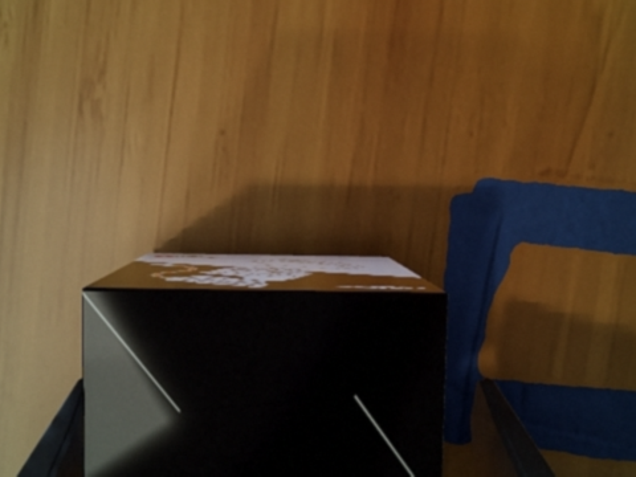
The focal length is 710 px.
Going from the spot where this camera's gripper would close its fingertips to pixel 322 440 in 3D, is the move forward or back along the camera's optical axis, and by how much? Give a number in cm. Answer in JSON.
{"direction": "back", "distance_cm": 2.7}

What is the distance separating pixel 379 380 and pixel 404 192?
0.227 ft

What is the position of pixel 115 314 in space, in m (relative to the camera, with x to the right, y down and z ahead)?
(-0.032, 0.012, 0.111)

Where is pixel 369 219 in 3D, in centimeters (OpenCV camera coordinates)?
(1.2, -0.5, 17.4)

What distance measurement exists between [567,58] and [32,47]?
128 millimetres

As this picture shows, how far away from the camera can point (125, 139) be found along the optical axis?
16.9 cm

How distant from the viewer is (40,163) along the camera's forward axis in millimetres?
168

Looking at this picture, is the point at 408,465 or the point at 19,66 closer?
the point at 408,465

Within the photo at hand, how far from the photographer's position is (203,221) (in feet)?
0.562

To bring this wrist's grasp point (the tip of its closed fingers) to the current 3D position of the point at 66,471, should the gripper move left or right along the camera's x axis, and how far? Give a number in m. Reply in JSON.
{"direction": "left", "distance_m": 0.037}

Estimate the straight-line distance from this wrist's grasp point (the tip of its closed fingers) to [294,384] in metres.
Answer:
0.029

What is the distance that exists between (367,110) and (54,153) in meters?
0.076

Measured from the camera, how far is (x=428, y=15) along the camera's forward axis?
0.559ft

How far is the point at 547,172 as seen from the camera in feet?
0.576

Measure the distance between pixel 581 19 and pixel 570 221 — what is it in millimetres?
48

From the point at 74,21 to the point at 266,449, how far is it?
0.111 metres

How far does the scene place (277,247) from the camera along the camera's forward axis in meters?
0.173

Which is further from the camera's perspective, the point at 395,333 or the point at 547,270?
the point at 547,270

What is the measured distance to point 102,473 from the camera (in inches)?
4.45

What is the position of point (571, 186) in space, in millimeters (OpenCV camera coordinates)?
(62, -13, 176)

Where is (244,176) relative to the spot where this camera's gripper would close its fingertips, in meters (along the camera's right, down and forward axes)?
(-0.011, -0.047, 0.029)

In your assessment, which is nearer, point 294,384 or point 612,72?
point 294,384

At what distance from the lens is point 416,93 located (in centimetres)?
17.2

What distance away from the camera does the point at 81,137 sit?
168 millimetres

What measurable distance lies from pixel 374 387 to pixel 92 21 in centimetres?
11.0
